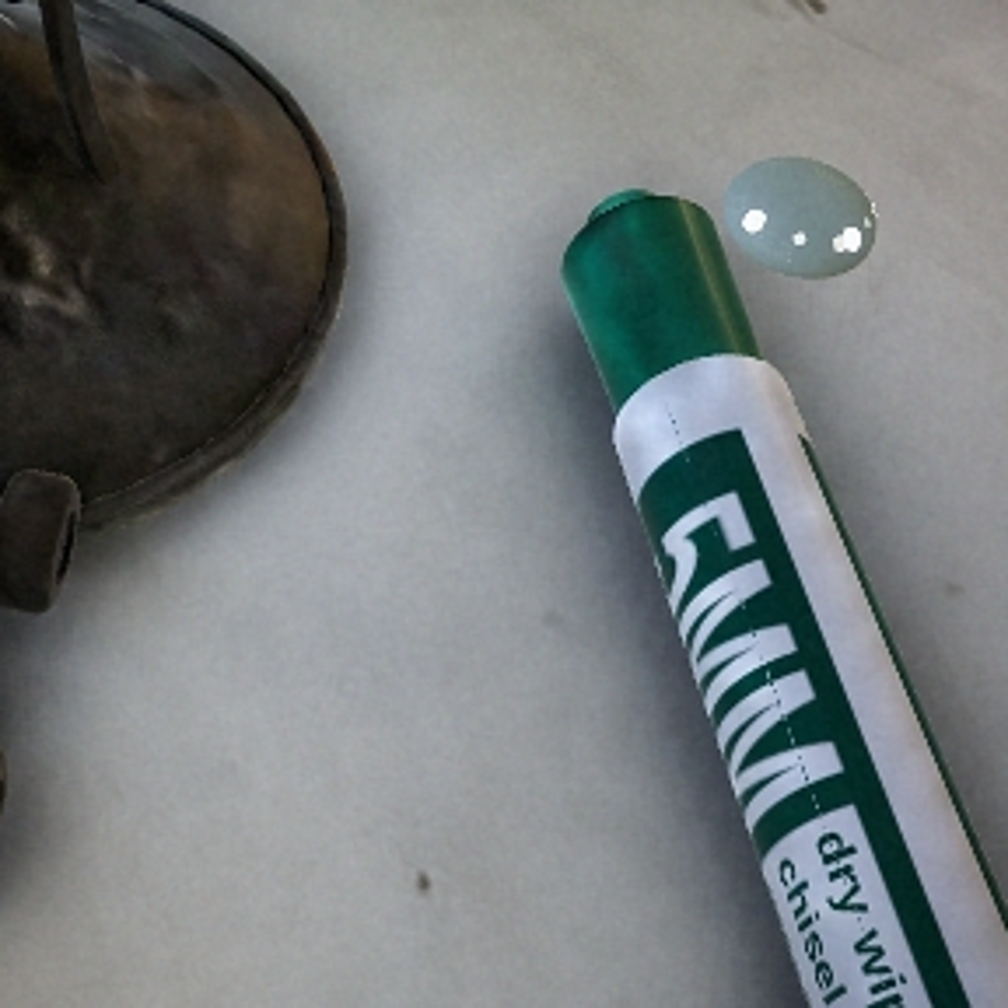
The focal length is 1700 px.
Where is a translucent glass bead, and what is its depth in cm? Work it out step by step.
Position in the image: (789, 208)
Edges: (725, 218), (874, 218)
Apparent size = 874 − 725 = 149 px
Actual size ≈ 1.7 cm
Distance = focal length × actual size / apparent size = 1700 × 1.7 / 149 = 19.4 cm
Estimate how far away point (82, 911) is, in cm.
14.2
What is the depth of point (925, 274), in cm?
20.3
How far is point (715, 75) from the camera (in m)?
0.222
